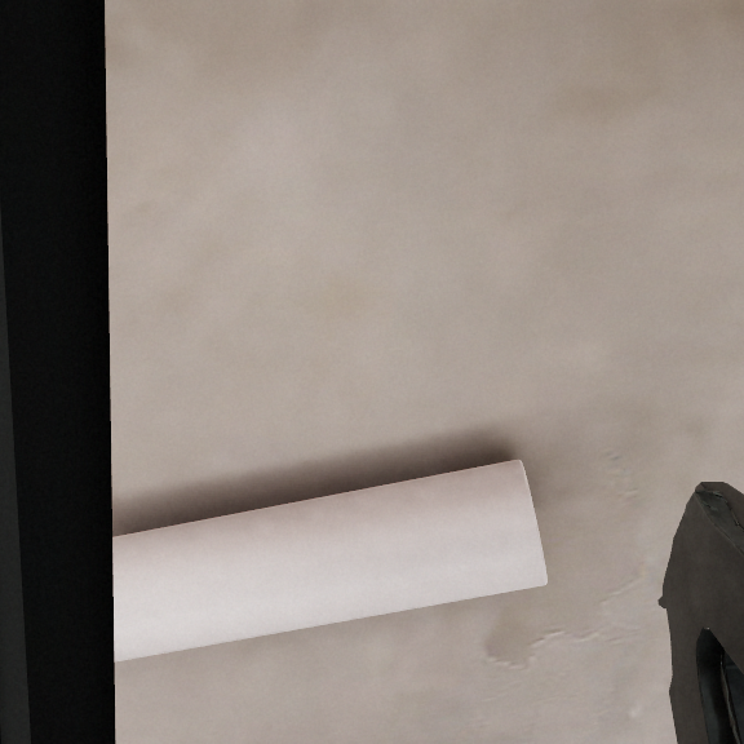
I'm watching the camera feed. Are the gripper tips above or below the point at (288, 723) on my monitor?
above
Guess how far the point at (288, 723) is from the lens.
0.361 m
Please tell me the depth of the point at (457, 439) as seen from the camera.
0.294 m
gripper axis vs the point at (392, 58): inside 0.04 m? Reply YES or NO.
YES
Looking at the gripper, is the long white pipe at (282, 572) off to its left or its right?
left
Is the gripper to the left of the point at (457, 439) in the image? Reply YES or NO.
YES
